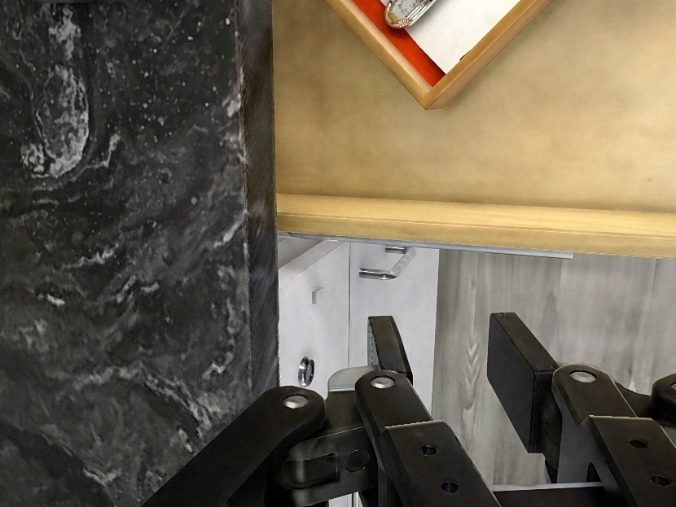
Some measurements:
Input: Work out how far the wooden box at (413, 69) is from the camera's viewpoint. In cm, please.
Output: 37.3
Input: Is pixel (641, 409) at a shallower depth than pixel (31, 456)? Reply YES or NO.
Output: YES.
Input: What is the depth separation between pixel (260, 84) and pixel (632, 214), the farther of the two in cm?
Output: 6.8
